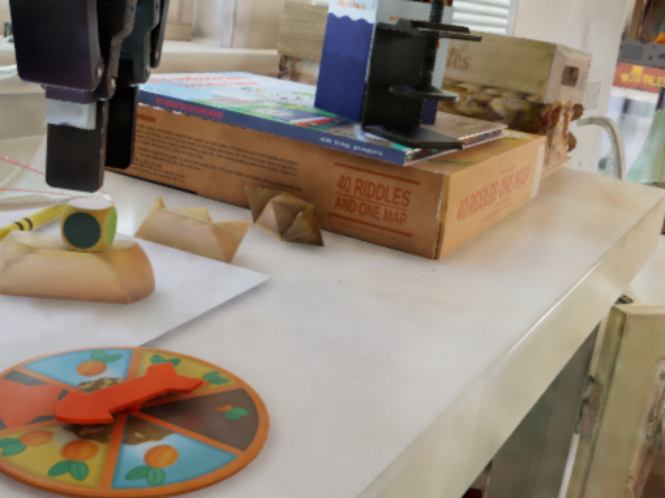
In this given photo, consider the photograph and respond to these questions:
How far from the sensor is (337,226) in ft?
1.73

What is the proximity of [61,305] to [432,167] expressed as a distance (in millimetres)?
237

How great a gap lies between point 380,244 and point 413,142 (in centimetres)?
6.5

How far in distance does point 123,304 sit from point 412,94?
22.4 cm

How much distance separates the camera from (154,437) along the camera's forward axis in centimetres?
27.2

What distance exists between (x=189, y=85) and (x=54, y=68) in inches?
13.35

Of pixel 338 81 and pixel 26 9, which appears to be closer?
pixel 26 9

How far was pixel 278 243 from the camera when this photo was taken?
49.7cm

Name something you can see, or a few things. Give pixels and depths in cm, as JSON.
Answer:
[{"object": "black clamp", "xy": [413, 59], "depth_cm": 54.3}, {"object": "green vase", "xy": [650, 163], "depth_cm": 167.9}, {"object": "round spinner", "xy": [127, 416], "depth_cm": 28.2}, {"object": "colour die", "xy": [86, 227], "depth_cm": 36.1}, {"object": "picture book", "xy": [270, 99], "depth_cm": 62.0}]

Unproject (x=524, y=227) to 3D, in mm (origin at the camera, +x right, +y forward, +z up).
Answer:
(140, 611, 16)

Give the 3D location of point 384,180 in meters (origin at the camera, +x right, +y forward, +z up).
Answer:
(0.031, 0.506, 0.041)

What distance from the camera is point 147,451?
264 millimetres

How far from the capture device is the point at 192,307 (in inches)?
14.98

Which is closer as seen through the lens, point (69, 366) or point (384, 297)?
point (69, 366)

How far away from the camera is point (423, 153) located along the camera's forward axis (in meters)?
0.52

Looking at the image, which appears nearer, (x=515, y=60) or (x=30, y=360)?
(x=30, y=360)

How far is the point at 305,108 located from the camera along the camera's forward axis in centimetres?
60.1

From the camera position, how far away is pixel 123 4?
1.045ft
